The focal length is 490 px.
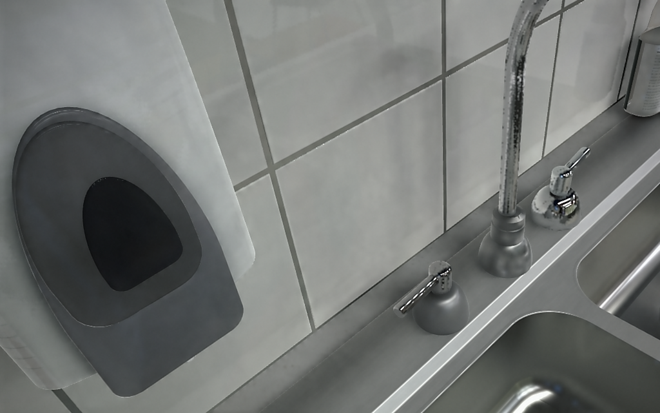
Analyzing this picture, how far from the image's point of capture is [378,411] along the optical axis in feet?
1.397

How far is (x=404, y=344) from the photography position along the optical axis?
473mm

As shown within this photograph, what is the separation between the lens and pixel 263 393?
46.0cm

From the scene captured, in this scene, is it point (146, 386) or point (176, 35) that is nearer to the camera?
point (176, 35)

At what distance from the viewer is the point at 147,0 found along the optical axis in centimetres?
19.7

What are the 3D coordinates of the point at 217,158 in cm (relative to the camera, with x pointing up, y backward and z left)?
(2.4, -24.5, 5.6)

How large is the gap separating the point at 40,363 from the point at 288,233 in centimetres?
22.6

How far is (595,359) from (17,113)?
52.2cm

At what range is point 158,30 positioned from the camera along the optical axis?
0.203 m

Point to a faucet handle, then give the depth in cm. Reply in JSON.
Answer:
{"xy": [434, 283], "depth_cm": 45.0}

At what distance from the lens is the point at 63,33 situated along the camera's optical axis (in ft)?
0.577

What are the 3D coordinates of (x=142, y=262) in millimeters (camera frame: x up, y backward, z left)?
(-24, -214, 81)

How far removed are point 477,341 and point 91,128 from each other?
1.318 feet

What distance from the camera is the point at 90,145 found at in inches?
7.42

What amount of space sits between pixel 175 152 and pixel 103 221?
0.145ft

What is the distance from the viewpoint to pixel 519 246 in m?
0.506

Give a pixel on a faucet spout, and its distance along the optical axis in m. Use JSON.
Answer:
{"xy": [519, 53], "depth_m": 0.389}

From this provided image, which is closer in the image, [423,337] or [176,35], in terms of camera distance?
[176,35]

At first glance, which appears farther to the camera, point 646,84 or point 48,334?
point 646,84

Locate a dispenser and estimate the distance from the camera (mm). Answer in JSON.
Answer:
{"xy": [162, 286], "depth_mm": 226}
